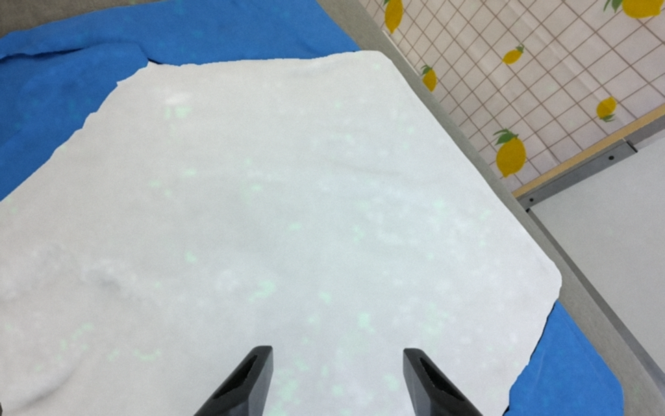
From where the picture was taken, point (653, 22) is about 21.7 in away.
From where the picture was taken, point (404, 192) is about 10.0 in away.
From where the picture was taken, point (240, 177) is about 7.8 in away.
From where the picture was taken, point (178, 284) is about 6.2 in away.
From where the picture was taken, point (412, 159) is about 11.2 in away.
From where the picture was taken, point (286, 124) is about 9.1 in away.
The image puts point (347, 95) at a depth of 11.3 in.
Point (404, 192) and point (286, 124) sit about 4.5 in from each other.
